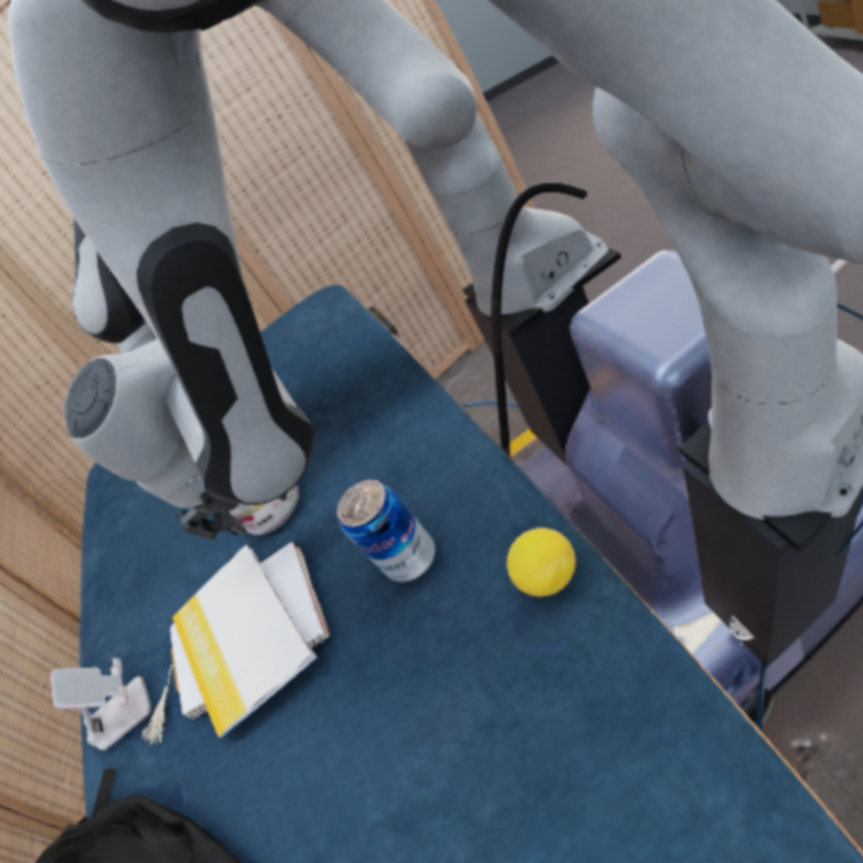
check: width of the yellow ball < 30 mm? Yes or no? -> no
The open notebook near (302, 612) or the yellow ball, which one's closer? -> the yellow ball
